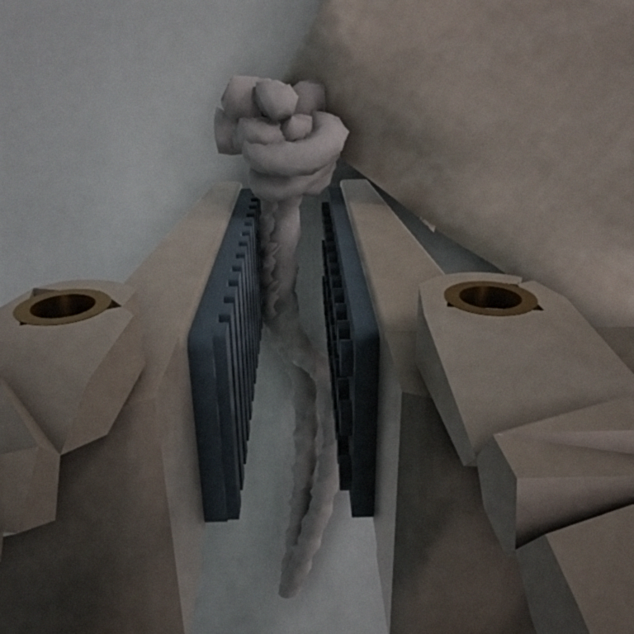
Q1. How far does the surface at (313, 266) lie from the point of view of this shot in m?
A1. 0.124 meters

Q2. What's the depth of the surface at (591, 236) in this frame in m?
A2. 0.084 meters

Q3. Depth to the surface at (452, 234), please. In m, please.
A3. 0.086 meters

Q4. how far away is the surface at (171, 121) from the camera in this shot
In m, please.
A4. 0.127 meters

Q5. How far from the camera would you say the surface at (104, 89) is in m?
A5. 0.129 meters

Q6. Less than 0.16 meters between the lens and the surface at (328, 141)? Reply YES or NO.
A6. YES

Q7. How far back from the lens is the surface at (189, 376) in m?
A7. 0.053 meters

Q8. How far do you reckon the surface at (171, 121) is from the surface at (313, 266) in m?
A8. 0.040 meters

